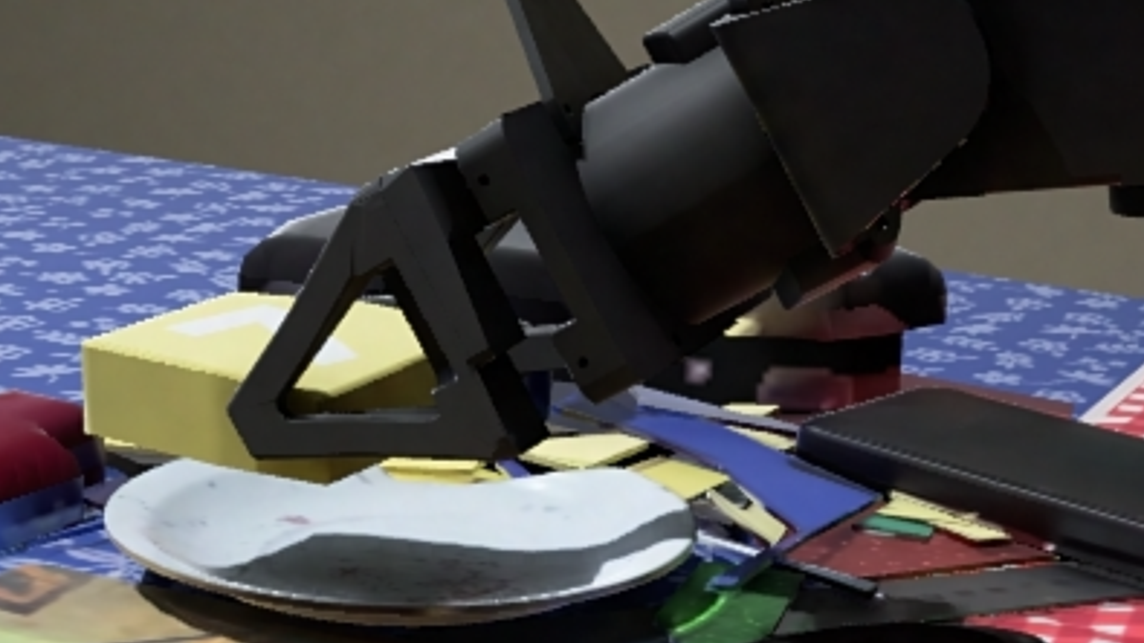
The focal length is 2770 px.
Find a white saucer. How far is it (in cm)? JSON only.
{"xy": [603, 534], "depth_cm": 75.1}
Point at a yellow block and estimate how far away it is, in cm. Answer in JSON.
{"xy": [212, 351], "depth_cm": 66.6}
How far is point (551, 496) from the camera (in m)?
0.775
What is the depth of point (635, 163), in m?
0.615
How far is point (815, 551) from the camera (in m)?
0.773
